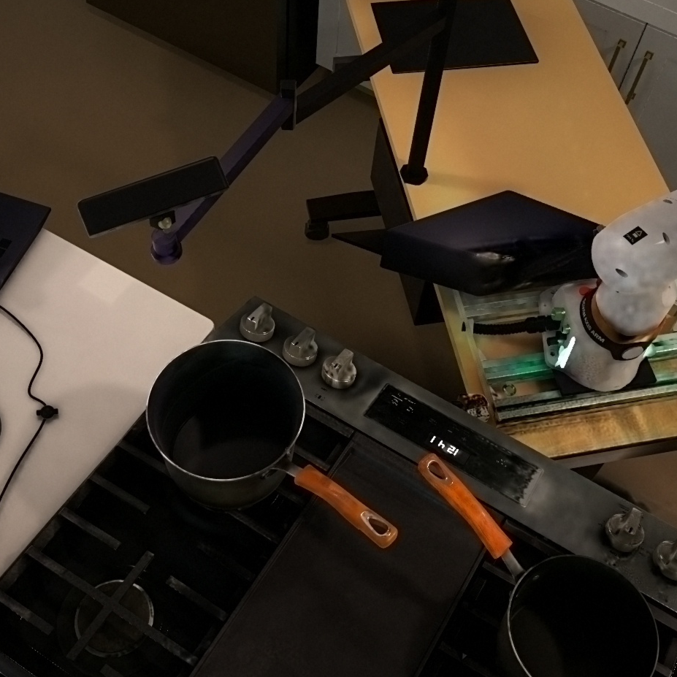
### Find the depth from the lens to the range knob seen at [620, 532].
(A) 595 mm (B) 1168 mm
(B) 1168 mm

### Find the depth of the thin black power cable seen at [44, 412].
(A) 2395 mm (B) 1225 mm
(B) 1225 mm

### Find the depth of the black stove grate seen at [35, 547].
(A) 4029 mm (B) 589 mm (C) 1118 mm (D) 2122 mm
(C) 1118 mm

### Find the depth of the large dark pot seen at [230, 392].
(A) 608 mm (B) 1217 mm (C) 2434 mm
(B) 1217 mm

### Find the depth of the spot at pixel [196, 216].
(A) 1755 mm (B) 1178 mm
(B) 1178 mm

